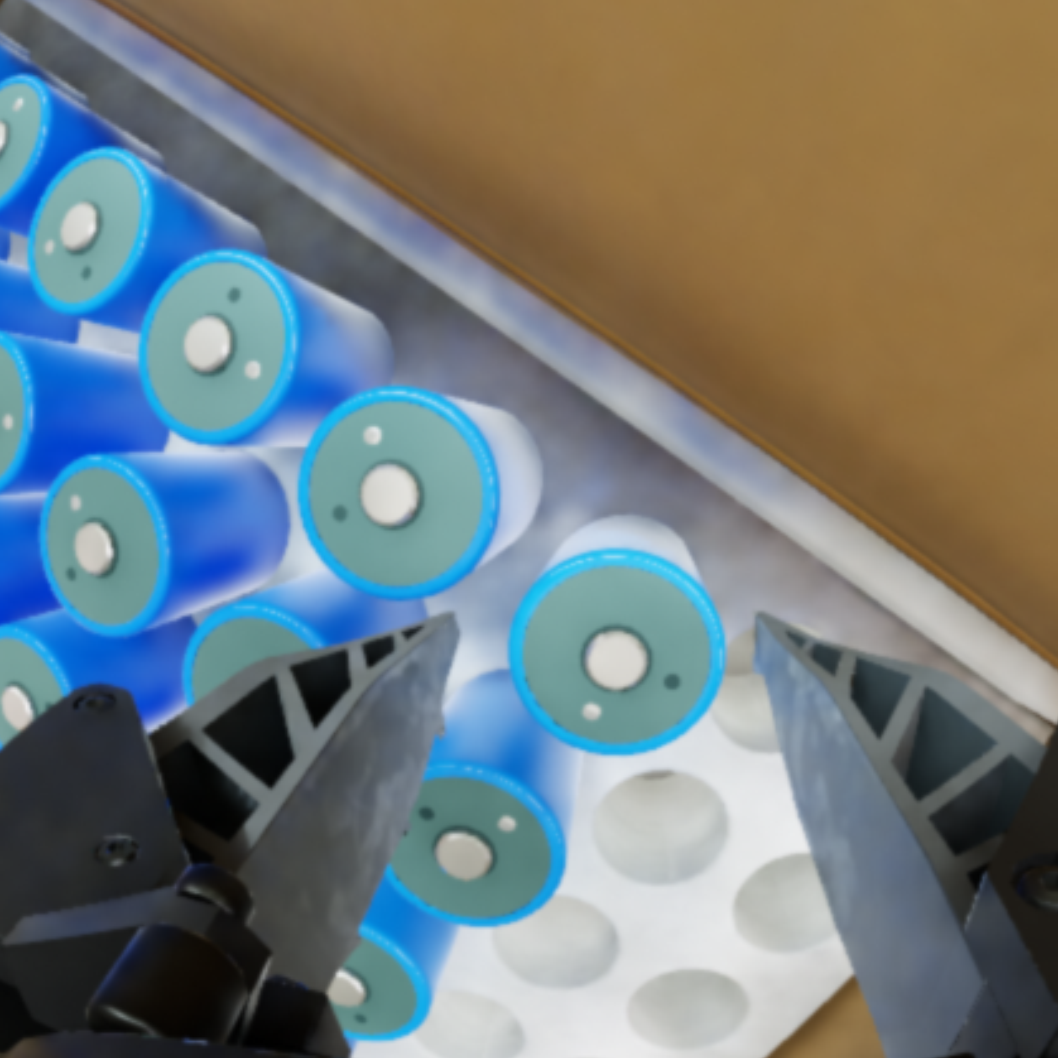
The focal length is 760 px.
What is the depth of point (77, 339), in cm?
19.3
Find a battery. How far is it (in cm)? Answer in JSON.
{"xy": [112, 534], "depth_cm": 13.3}
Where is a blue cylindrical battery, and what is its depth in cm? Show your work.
Position in the image: (602, 624)
Edge pixels: (515, 691), (709, 594)
Size in the image = √((709 − 515)² + (691 − 594)²) = 217 px
Physical size ≈ 4.0 cm
Distance from the camera = focal length × physical size / size in the image = 760 × 4.0 / 217 = 14.0 cm
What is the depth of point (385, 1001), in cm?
13.0
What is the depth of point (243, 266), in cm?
13.5
